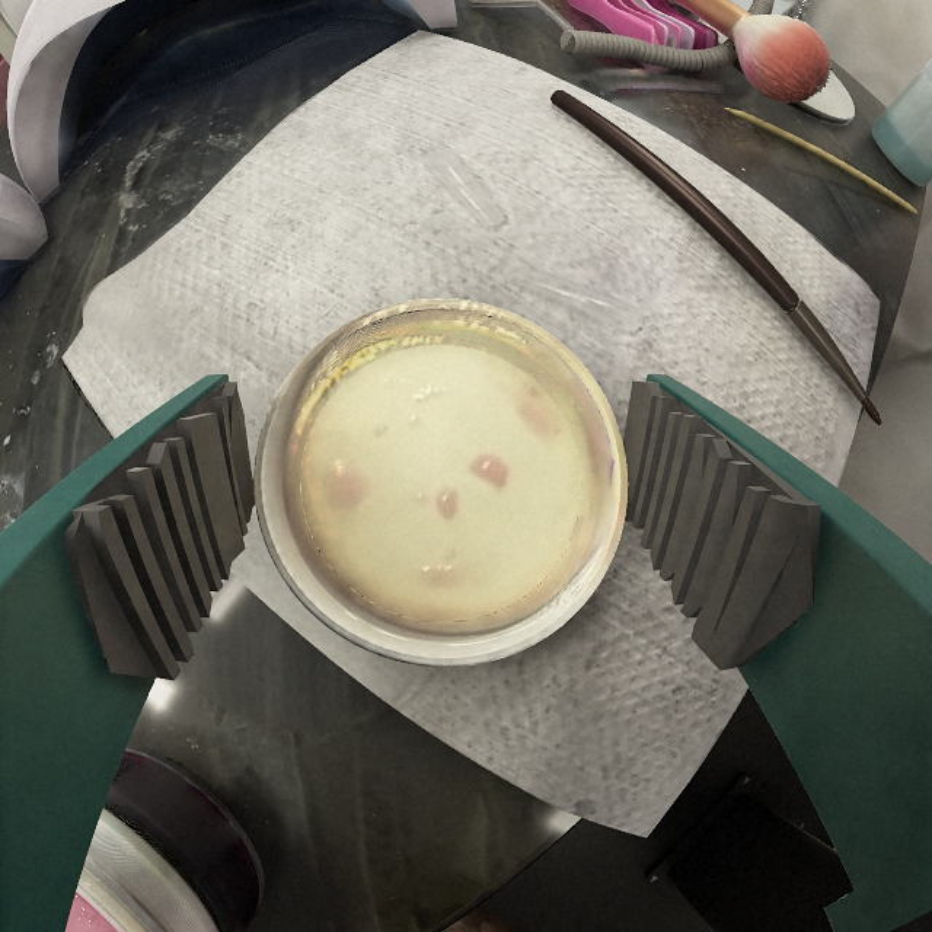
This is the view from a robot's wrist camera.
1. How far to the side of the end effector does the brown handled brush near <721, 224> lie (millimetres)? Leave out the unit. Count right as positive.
+87
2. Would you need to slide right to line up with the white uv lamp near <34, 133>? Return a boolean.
false
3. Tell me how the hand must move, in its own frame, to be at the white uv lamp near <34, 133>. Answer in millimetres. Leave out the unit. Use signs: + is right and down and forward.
[-145, -97, +75]
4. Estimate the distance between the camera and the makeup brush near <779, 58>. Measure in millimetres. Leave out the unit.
112
